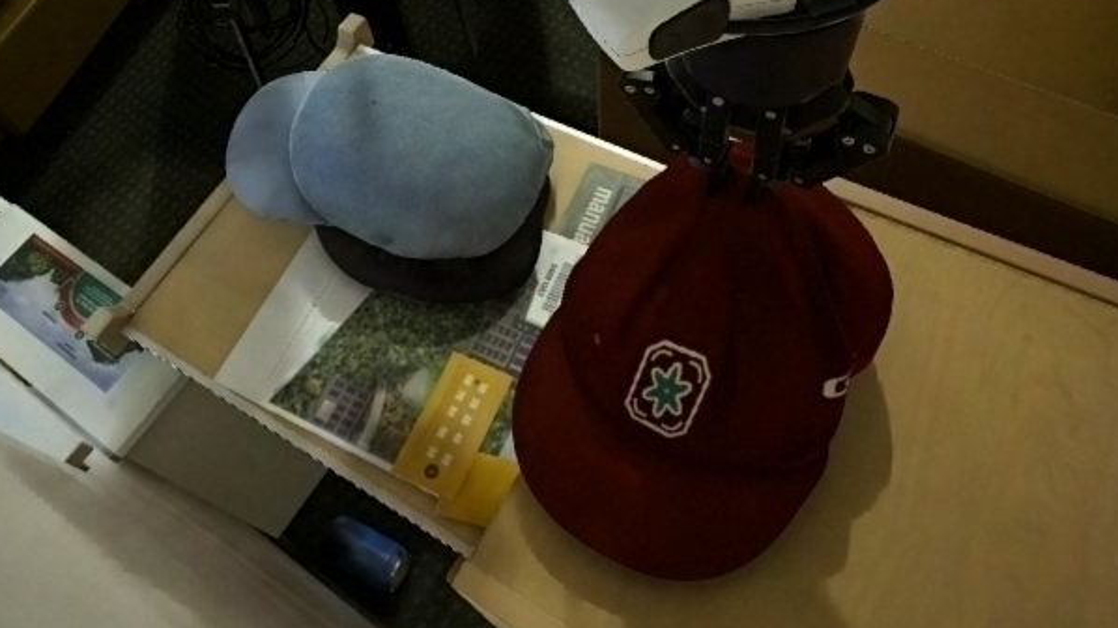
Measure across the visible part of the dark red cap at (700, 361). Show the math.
Real size ≈ 17.6 cm
Endpoints: (562, 291), (835, 430)
Size in the image = √((835 - 562)² + (430 - 291)²) = 306 px
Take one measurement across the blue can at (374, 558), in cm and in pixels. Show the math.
Real size ≈ 12.9 cm
Endpoints: (325, 532), (404, 575)
Size in the image = √((404 - 325)² + (575 - 532)²) = 90 px
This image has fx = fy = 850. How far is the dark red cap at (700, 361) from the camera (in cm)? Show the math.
Depth = focal length · real size / size in the image = 850 · 17.6 / 306 = 48.9 cm
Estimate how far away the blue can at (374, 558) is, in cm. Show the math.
Depth = focal length · real size / size in the image = 850 · 12.9 / 90 = 121.8 cm
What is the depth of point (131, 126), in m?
1.781
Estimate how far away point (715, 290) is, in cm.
49.0
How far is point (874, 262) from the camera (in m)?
0.492
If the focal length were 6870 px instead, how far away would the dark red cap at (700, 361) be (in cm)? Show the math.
Depth = focal length · real size / size in the image = 6870 · 17.6 / 306 = 395.1 cm
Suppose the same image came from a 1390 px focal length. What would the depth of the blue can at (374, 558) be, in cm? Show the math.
Depth = focal length · real size / size in the image = 1390 · 12.9 / 90 = 199.2 cm
